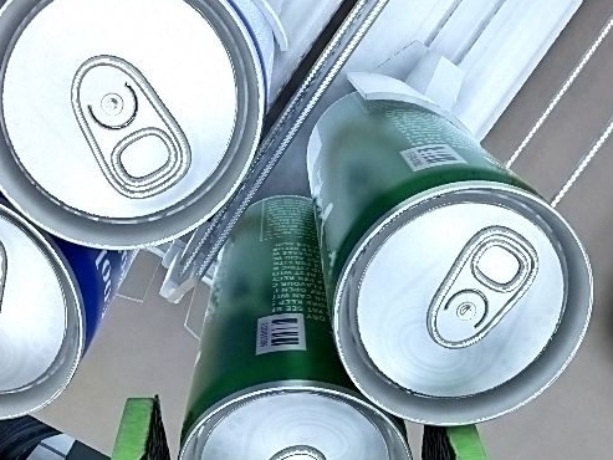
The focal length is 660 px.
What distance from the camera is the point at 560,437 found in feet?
1.023

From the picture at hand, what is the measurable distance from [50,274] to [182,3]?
0.057m

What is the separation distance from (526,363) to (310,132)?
5.45 inches

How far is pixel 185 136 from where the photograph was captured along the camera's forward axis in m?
0.112

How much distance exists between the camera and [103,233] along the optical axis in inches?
4.60

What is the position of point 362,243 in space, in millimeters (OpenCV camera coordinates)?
(10, 2, 116)

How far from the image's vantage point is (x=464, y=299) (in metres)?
0.123

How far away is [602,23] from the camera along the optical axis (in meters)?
0.244

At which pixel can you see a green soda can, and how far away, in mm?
(455, 272), 121 mm

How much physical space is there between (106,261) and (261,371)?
0.134ft

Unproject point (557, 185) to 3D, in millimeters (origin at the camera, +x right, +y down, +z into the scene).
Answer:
(106, -20, 267)

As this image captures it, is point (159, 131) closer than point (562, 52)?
Yes

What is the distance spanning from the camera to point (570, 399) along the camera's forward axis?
304mm

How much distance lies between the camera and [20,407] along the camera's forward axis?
128 millimetres

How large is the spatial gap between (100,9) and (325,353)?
0.271ft

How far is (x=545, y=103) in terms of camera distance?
0.255 m
